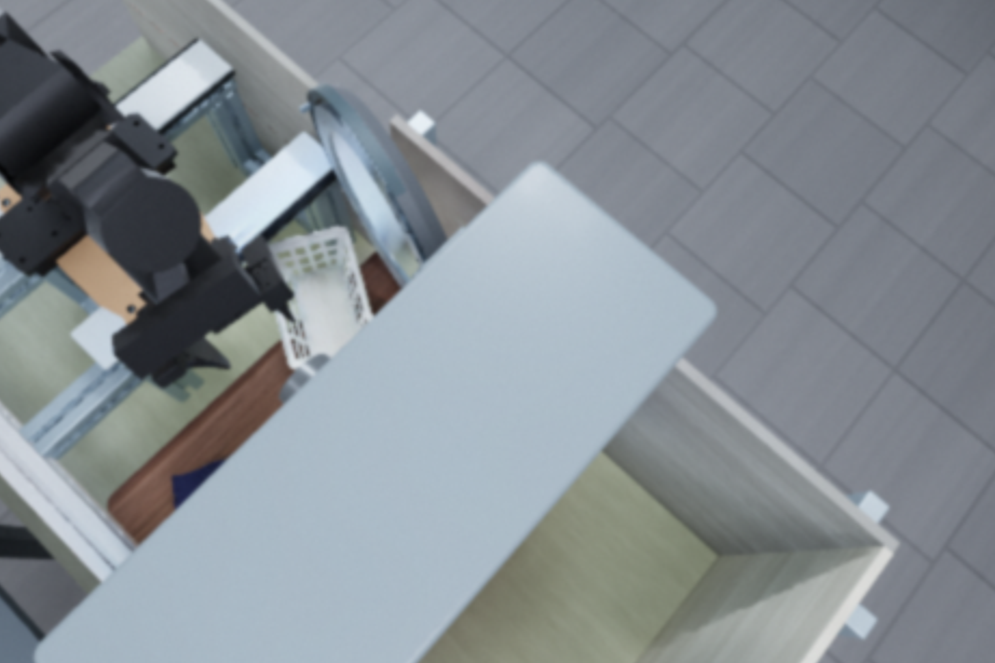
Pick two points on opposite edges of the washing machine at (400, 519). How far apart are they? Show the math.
Actual size ≈ 14.2 cm
Endpoints: (285, 403), (476, 596)
Apparent size = √((476 - 285)² + (596 - 403)²) = 272 px
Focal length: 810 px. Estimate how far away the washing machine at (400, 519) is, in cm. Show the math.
Depth = focal length · actual size / apparent size = 810 · 14.2 / 272 = 42.3 cm
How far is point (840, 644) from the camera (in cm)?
169.0
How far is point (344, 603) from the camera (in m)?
0.404
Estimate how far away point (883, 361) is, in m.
1.886
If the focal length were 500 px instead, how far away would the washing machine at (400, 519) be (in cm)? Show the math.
Depth = focal length · actual size / apparent size = 500 · 14.2 / 272 = 26.1 cm
